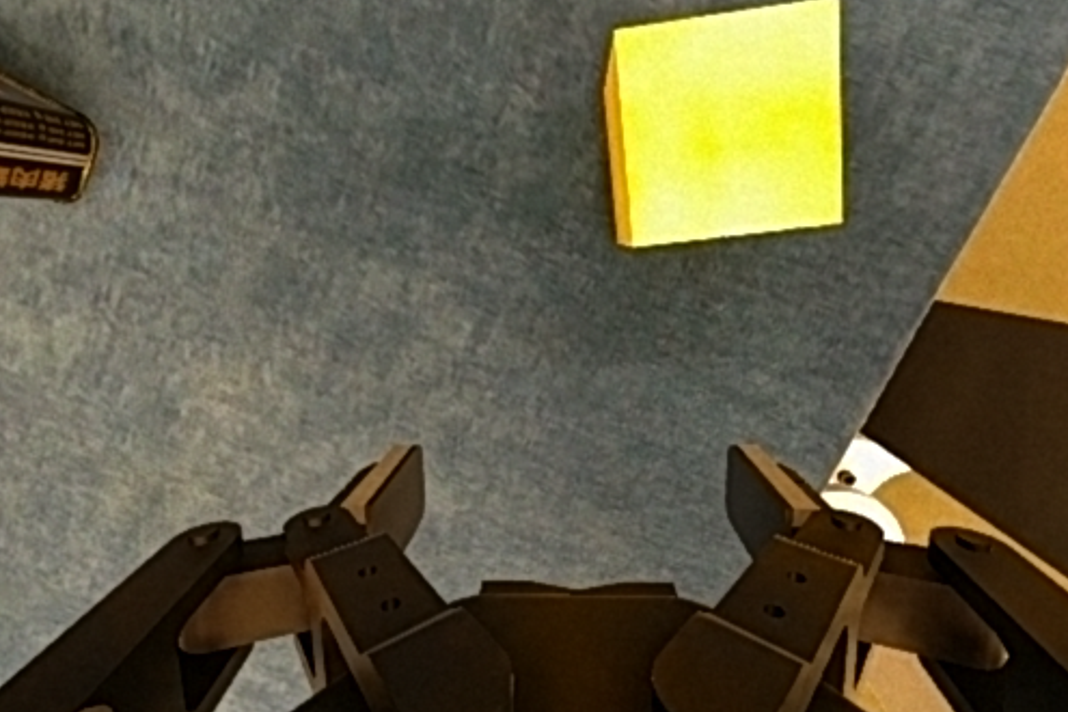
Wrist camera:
Input: What's the minimum gripper opening that fits around the yellow block, in cm? Roughly is fine.
Output: 8 centimetres
Input: Give me the depth of the yellow block. Report lengths in cm. Roughly is fine.
Output: 16 centimetres
